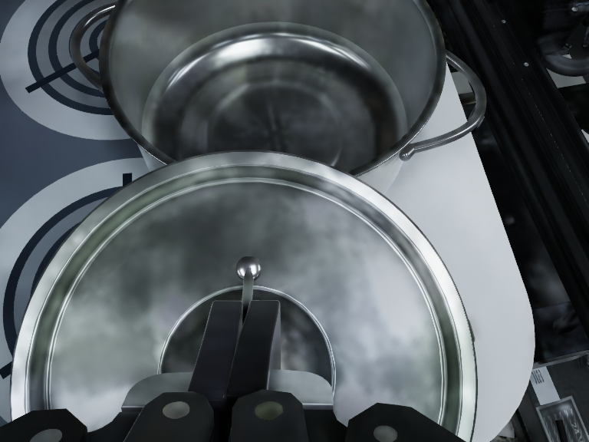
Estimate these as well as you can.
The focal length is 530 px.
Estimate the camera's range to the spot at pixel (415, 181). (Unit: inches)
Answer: 9.0 in
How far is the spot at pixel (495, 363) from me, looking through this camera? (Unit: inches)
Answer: 7.7 in
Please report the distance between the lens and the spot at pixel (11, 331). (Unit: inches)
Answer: 7.7 in
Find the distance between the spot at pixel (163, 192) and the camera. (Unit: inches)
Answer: 5.8 in
